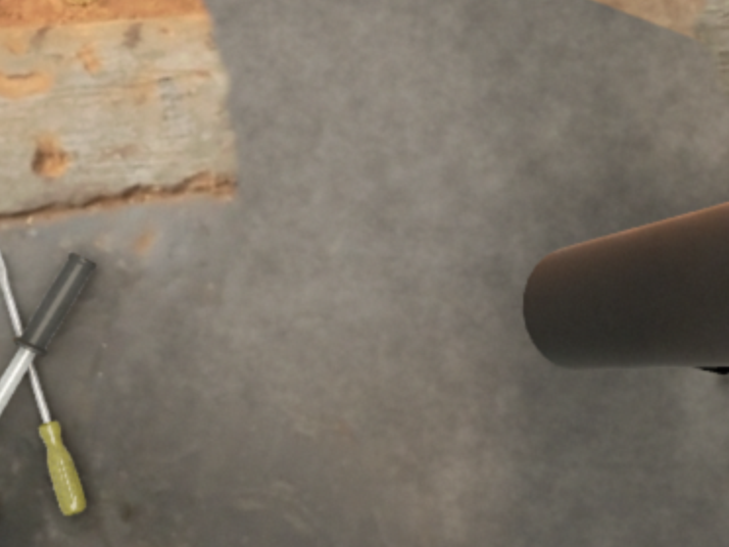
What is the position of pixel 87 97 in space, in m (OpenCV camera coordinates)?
(-0.333, -0.215, 1.216)

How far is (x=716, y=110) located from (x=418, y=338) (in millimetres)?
468

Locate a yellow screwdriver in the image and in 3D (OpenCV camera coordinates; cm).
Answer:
[55, 457], at (-35.6, 21.7, 115.8)

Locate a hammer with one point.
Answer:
(57, 306)

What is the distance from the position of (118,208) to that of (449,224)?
404 millimetres

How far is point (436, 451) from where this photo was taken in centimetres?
112.8

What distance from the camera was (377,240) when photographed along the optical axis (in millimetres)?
1158

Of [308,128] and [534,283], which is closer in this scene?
[534,283]

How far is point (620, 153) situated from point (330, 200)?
364mm

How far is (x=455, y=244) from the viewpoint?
3.759 feet

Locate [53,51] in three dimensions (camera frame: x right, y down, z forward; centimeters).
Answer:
(-37.4, -27.1, 122.6)

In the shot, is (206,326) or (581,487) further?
(206,326)

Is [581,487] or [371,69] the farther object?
[371,69]

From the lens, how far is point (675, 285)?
0.276m

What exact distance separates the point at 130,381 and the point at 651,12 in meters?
0.787

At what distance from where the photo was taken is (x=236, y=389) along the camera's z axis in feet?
3.820

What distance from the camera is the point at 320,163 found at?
117.4 centimetres

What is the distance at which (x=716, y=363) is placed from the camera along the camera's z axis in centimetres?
28.4

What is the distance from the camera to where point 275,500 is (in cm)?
114.7
